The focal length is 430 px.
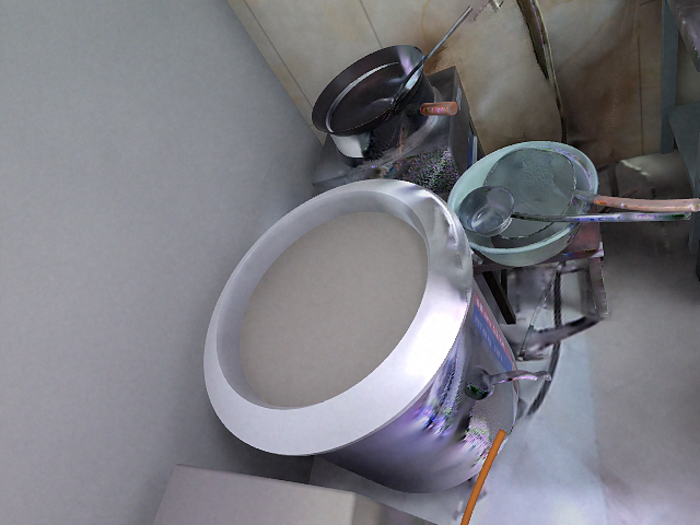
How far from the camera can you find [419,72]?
1384 millimetres

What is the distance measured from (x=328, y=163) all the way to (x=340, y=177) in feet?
0.35

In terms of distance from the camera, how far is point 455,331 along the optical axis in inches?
30.14

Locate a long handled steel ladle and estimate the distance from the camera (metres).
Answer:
(492, 203), 1.294 metres

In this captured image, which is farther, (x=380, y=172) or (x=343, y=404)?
(x=380, y=172)

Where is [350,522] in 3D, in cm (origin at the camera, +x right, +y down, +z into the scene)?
(0.1, 43.3, 70.8)

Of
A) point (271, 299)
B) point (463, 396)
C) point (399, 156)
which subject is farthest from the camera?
point (399, 156)

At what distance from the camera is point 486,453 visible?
43.95 inches

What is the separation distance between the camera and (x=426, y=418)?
862 mm

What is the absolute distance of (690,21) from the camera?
3.109 ft

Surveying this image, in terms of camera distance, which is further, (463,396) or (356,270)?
(356,270)

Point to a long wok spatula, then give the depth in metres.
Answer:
(442, 42), 1.311 metres

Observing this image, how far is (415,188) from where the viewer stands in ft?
3.35

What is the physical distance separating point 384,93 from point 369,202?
22.15 inches

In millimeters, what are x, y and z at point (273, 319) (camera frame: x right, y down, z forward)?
(-192, 145, 1072)

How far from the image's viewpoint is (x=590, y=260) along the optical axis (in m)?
1.21

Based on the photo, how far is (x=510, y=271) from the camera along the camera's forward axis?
168.3cm

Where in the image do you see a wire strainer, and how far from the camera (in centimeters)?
(527, 175), 127.4 centimeters

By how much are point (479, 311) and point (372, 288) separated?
249 mm

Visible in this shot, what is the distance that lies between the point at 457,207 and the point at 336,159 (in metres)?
0.51
